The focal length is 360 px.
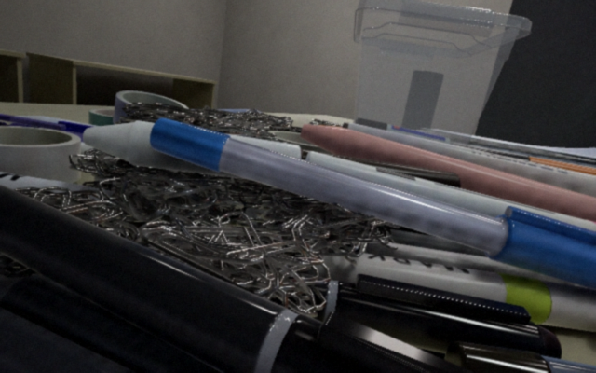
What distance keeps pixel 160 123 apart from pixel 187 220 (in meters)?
0.028

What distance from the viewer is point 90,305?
0.208 feet

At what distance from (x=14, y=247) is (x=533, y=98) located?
6.574 ft

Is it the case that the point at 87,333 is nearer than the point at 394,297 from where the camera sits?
Yes

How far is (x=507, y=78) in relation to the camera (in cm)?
169.6

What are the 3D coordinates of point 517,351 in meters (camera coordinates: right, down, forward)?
(0.042, 0.031, 0.069)

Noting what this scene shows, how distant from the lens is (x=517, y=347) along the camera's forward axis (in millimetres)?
76

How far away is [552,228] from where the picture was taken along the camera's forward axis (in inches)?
3.71

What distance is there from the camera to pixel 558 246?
9.3cm

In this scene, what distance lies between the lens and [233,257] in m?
0.069

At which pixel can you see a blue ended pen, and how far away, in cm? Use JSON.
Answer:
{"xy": [569, 259], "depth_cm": 9.2}

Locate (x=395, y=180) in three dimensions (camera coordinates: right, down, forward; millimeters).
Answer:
(29, -2, 108)

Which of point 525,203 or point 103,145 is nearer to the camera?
point 103,145

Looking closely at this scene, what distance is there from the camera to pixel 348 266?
9.5 centimetres

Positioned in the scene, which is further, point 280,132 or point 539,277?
point 280,132

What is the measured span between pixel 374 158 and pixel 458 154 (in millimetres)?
64

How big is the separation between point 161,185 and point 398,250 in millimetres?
72

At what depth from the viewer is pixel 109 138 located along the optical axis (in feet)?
0.347
